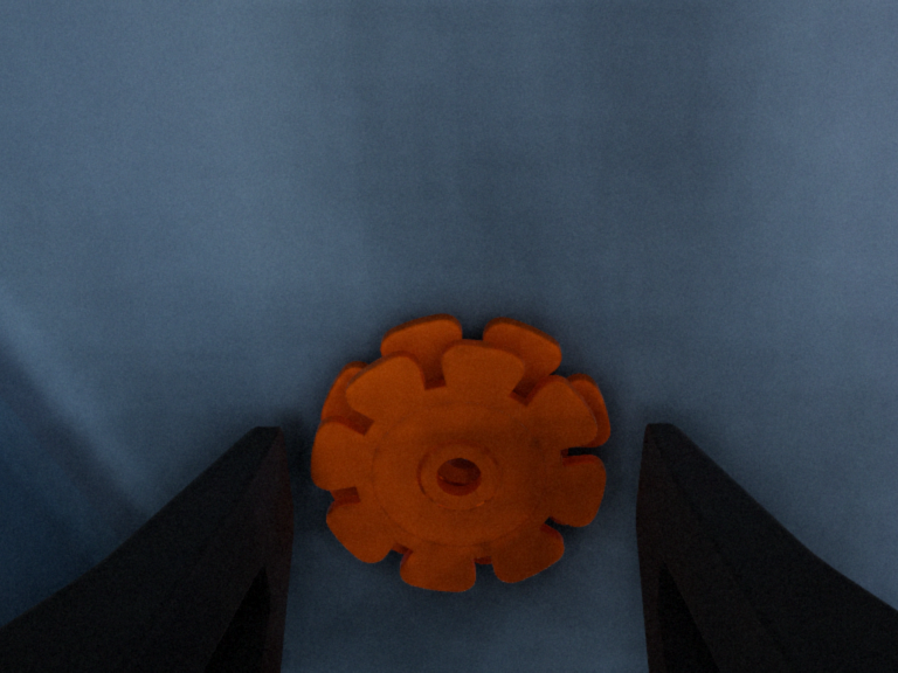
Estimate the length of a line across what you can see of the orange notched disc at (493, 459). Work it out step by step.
Real span ≈ 3.0 cm
Endpoints: (327, 490), (591, 441)
Span in pixels = sqrt((591 - 327)^2 + (490 - 441)^2) = 269 px
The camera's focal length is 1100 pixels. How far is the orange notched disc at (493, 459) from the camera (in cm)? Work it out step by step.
Depth = focal length * real span / span in pixels = 1100 * 3.0 / 269 = 12.3 cm
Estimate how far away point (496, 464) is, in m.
0.12
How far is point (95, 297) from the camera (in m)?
0.12
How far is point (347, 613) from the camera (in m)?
0.14
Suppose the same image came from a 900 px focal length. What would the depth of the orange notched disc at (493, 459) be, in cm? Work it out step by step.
Depth = focal length * real span / span in pixels = 900 * 3.0 / 269 = 10.0 cm
